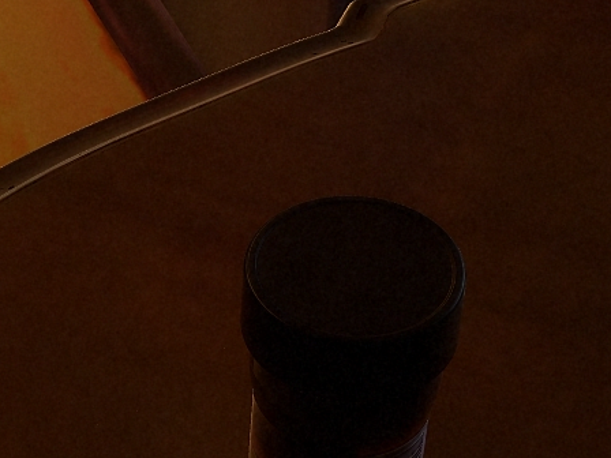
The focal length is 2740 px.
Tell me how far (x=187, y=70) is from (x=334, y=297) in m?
1.302

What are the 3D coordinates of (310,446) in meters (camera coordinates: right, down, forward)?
(0.001, 0.050, 0.626)

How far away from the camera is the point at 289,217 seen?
62.7 centimetres

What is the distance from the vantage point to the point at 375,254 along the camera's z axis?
2.031 ft

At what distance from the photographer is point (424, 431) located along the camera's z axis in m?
0.640

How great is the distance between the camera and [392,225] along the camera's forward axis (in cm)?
62.7

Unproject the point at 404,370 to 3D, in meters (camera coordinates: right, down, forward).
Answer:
(0.022, 0.031, 0.606)

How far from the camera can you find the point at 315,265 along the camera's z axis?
2.019 feet

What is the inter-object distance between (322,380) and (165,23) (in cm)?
133.0

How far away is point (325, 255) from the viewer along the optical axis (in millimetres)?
618

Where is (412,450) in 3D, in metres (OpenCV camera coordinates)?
(0.025, 0.051, 0.637)

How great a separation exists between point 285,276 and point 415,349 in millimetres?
34

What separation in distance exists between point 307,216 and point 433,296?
0.038 metres

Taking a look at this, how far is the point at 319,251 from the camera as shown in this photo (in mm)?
619

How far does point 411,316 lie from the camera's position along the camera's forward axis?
60.5cm

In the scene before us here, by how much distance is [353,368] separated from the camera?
60.2 cm
